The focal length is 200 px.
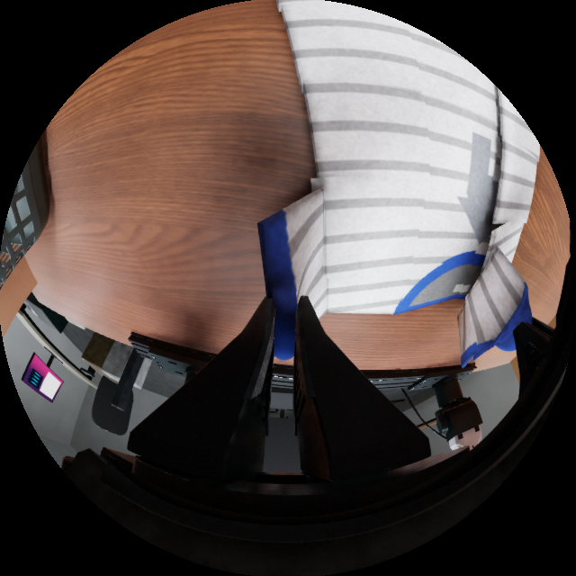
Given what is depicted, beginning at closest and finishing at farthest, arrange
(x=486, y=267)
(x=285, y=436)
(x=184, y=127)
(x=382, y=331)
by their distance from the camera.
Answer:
1. (x=184, y=127)
2. (x=486, y=267)
3. (x=382, y=331)
4. (x=285, y=436)

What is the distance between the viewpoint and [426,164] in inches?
3.73

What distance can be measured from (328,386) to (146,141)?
0.591 ft

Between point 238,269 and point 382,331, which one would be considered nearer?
point 238,269

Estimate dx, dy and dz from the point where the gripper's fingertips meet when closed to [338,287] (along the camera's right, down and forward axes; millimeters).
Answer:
(46, -11, 72)

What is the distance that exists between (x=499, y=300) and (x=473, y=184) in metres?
0.098

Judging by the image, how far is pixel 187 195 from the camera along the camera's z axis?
0.126 metres

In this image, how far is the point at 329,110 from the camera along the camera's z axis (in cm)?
8.1

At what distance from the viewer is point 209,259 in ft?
0.542

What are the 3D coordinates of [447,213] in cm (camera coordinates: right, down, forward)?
(12.8, -6.0, 11.7)

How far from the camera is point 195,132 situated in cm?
9.4

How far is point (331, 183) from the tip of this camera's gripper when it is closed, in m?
0.081

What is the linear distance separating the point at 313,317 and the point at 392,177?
0.354 feet

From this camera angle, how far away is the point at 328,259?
14.7 centimetres

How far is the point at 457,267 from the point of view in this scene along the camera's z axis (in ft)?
0.491

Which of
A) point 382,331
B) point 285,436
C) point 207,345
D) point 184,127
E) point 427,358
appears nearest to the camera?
point 184,127

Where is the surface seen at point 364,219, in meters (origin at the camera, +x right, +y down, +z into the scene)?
(0.053, -0.047, 0.125)

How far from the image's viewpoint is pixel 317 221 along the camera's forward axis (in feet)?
0.364

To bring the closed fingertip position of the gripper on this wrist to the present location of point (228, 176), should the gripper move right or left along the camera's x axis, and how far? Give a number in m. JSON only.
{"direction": "left", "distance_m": 0.039}

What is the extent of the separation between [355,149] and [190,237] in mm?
140

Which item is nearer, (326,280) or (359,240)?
(359,240)

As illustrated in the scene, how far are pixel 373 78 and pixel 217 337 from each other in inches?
11.90

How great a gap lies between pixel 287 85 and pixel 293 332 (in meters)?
0.140

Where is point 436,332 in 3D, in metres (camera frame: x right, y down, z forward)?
(0.219, 0.065, 0.232)

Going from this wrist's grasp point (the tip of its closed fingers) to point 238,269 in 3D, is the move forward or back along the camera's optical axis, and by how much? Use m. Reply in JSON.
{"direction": "forward", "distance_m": 0.074}

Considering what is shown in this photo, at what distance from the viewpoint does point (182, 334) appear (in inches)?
9.89

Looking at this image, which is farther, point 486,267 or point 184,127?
point 486,267
